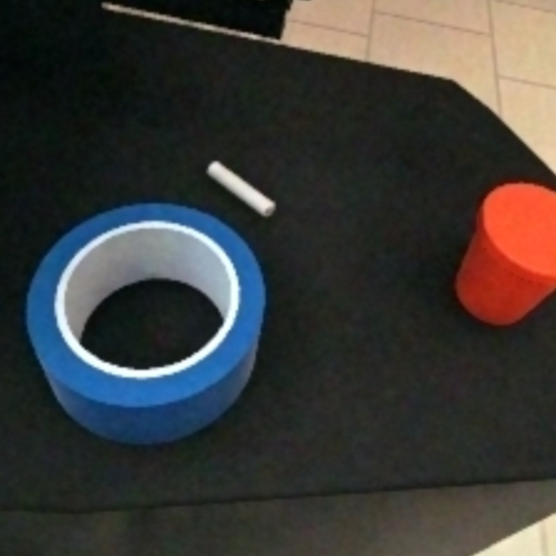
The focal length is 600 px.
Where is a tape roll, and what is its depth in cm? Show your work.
Location: (207, 249)
Opposite edges: (146, 203), (146, 444)
Size in the image = 444 - 203 = 241 px
True size ≈ 11.0 cm
Distance from the camera = focal length × true size / size in the image = 600 × 11.0 / 241 = 27.4 cm
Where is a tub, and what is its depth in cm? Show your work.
Location: (492, 279)
Opposite edges: (476, 213), (553, 290)
Size in the image = √((553 - 476)² + (290 - 213)²) = 109 px
True size ≈ 5.3 cm
Distance from the camera = focal length × true size / size in the image = 600 × 5.3 / 109 = 29.2 cm
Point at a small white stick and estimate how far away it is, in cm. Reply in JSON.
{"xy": [269, 209], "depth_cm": 35.5}
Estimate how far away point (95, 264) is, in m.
0.287
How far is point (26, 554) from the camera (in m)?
0.329
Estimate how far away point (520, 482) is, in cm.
28.9
